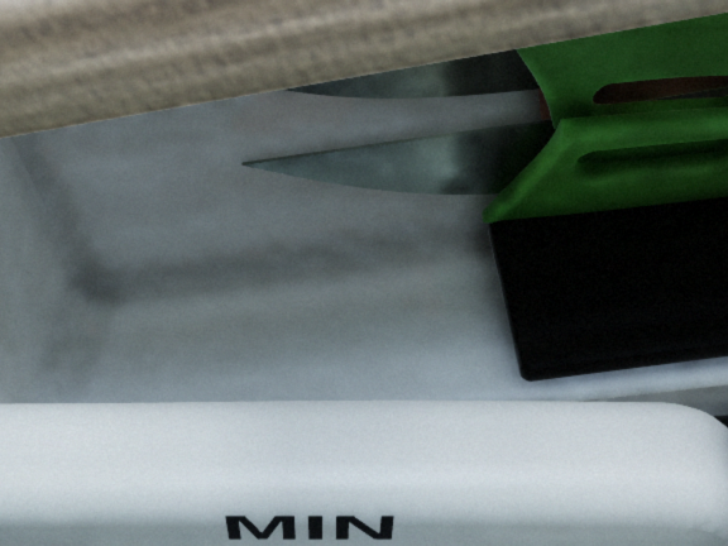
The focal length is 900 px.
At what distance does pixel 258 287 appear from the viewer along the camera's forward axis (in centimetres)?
19.4

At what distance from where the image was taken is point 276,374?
17.8cm

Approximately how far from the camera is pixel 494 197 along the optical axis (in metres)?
0.187

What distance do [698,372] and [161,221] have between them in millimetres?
110

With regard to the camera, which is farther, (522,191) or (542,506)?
(522,191)

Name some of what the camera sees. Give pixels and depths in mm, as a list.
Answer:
- green handled paring knife [440,167]: 178 mm
- green utensil [597,169]: 173 mm

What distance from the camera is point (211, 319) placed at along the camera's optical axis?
19.0 cm

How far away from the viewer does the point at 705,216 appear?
0.180m

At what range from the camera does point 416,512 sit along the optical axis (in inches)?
3.19

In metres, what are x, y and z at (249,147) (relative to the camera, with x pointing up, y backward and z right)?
(0.025, -0.176, -0.022)

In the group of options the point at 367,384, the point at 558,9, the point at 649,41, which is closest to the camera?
the point at 558,9

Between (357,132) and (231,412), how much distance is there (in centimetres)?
9.8

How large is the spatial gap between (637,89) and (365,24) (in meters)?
0.109

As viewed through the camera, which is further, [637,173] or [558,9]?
[637,173]

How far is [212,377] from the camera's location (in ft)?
0.592

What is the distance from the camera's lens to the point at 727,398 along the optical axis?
0.235 metres

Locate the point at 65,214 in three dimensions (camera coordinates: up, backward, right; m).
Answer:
(0.012, -0.185, -0.062)

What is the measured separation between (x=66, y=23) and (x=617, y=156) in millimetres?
126
